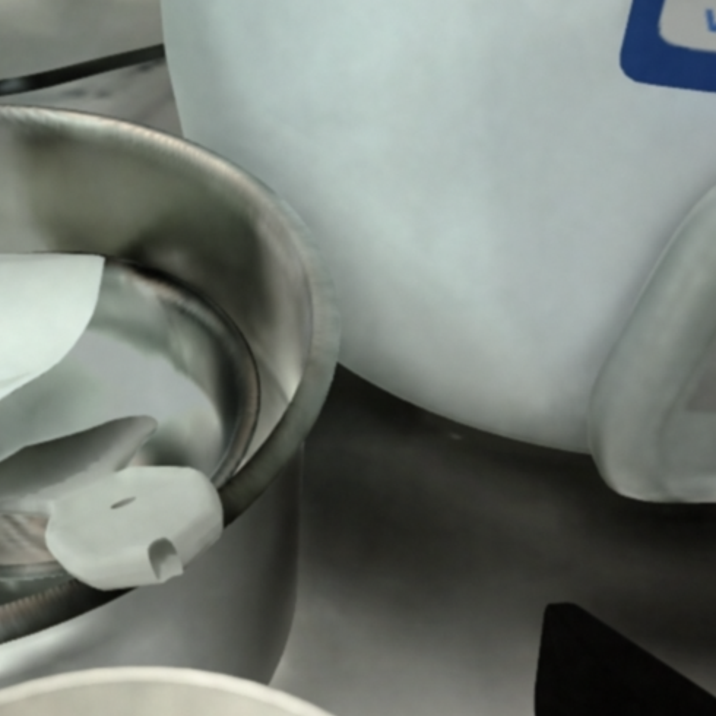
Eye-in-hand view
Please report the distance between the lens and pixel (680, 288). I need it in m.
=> 0.280 meters.
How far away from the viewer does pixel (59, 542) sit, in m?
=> 0.189 meters.
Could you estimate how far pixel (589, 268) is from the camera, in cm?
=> 29.7 centimeters.
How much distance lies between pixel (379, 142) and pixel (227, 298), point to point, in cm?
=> 7.1 centimeters.
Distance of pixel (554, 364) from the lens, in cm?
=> 32.6 centimeters.
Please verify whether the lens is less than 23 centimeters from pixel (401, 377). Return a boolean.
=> False
